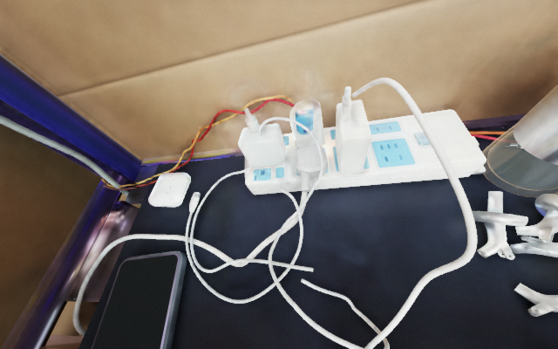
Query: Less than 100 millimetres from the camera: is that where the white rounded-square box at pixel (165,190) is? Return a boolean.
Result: false
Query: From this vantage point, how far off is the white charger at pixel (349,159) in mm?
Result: approximately 181 millimetres
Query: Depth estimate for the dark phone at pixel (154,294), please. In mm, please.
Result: approximately 196 millimetres
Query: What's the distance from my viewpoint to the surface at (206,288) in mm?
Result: approximately 201 millimetres
